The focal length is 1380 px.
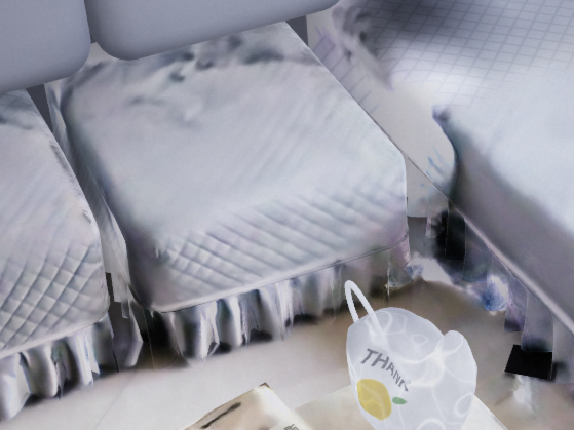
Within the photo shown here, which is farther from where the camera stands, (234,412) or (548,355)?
(548,355)

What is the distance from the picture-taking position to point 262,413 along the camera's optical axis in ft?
7.626

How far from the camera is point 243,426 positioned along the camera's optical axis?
7.528ft

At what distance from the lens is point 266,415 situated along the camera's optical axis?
231.7 centimetres

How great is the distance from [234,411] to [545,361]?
1002 mm

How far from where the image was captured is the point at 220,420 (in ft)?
7.616

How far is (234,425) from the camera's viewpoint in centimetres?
230.0

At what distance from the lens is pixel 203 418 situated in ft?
7.675

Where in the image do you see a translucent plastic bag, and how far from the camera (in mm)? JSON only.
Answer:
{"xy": [442, 369], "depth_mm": 2243}

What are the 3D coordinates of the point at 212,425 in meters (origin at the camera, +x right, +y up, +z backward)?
(-0.125, -0.351, -2.310)

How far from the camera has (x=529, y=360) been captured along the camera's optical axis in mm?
3098

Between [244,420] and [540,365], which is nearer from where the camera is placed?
[244,420]

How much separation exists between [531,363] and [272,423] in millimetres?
979

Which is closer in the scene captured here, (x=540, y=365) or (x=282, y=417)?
(x=282, y=417)

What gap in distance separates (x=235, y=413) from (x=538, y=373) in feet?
3.190

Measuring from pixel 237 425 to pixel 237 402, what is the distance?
0.247 ft

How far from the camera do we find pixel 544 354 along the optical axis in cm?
311.1

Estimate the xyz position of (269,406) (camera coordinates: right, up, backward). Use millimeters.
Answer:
(-29, -324, -2339)
